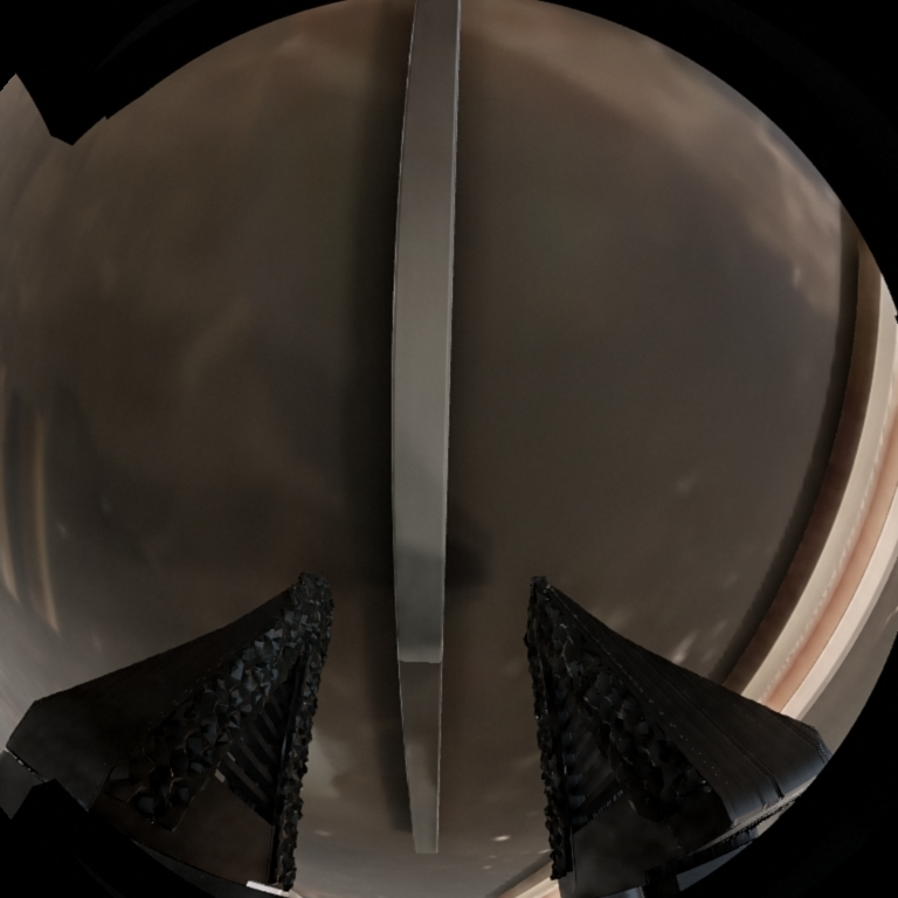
### How much lateral travel brings the tool tip in line with the spot at pixel (430, 213)?
Right: 0.2 centimeters.

### Which direction and how far sideways to align the fingertips with the spot at pixel (447, 13)?
Right: 0.5 centimeters.

### How far are the gripper fingertips from the spot at pixel (403, 132)?
11.4 centimeters.

### Camera frame question: should the TCP go up or down to point at the spot at pixel (447, 13)?
Up.

